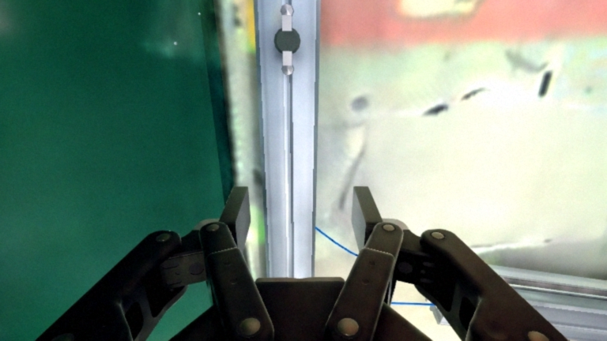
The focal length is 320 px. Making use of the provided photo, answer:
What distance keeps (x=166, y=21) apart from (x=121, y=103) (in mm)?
57

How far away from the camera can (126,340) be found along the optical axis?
87mm

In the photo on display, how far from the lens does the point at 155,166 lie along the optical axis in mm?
214

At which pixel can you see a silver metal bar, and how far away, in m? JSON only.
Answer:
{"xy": [282, 70], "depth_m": 0.148}

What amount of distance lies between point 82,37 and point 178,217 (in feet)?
0.404

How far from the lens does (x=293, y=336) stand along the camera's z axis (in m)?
0.088

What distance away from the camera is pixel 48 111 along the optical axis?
0.199 metres

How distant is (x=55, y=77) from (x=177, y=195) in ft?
0.323

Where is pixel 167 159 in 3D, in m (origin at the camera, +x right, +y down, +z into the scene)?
(-0.089, -0.007, 0.212)

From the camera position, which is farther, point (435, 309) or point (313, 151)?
point (435, 309)

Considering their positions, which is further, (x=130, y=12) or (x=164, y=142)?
(x=164, y=142)

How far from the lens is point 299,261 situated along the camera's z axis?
192 millimetres

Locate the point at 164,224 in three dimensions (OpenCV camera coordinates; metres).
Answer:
(-0.099, 0.039, 0.232)

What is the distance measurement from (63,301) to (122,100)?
0.177m

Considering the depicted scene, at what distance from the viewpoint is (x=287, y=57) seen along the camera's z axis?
14.1cm

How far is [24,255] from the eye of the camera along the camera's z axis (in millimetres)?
240

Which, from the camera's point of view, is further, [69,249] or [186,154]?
[69,249]

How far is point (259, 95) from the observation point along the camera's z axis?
0.155 metres
